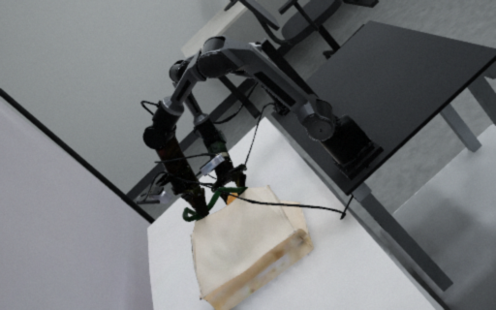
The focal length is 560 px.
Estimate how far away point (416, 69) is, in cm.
147.4
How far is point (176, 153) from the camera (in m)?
1.343
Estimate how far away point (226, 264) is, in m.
1.441
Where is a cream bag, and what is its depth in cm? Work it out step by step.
Pixel: (253, 232)
Edges: (192, 261), (310, 237)
Size in the image = √((310 − 192)² + (261 − 237)²) = 120 px
Physical size ≈ 32.2 cm
Depth = focal length × physical size ÷ size in the image = 560 × 32.2 ÷ 120 = 150.3 cm
